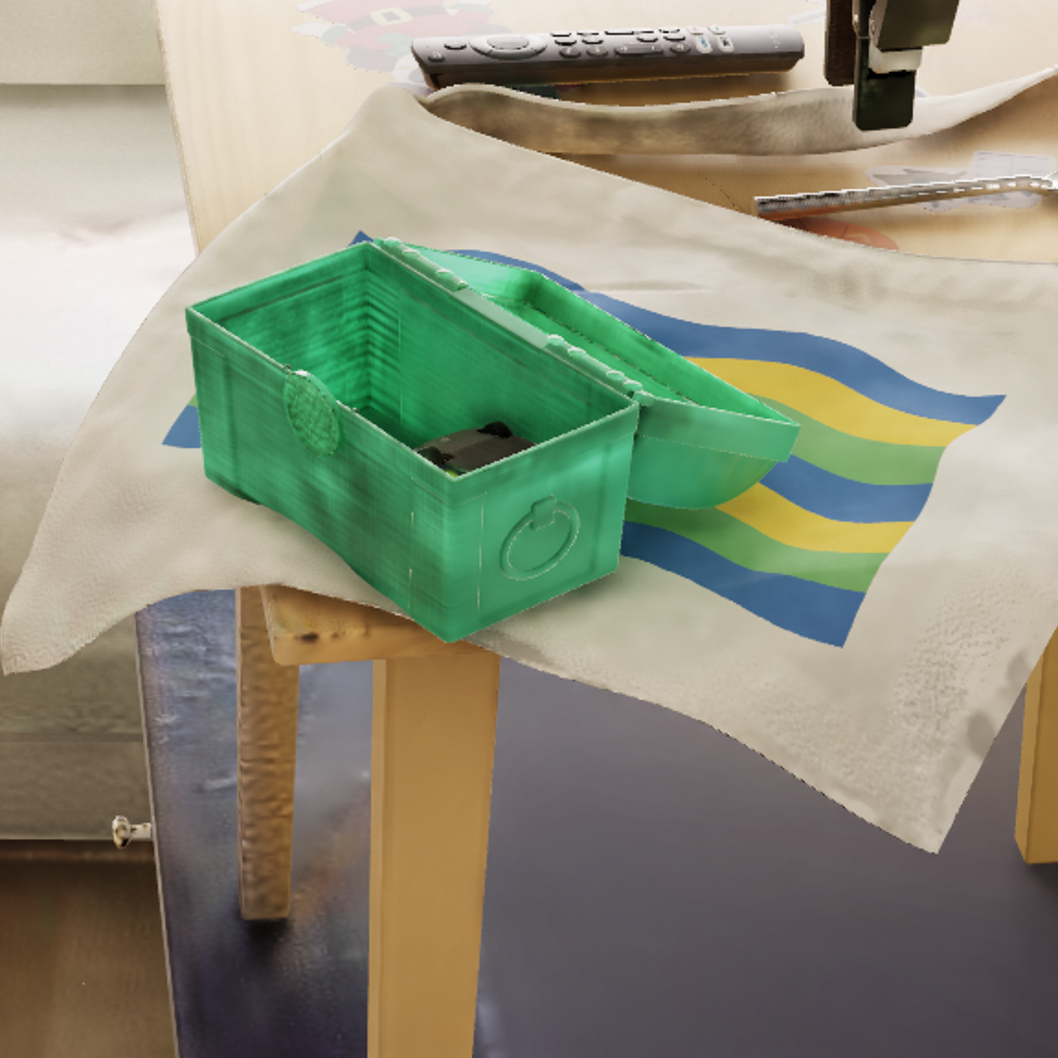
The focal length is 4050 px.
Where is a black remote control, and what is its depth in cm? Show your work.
Position in the image: (711, 57)
Edges: (419, 65), (804, 44)
Size in the image = √((804 − 419)² + (65 − 44)²) = 386 px
True size ≈ 15.4 cm
Depth = focal length × true size ÷ size in the image = 4050 × 15.4 ÷ 386 = 161.6 cm
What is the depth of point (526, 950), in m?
1.972
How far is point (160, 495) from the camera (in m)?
1.337
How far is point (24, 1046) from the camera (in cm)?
259.4
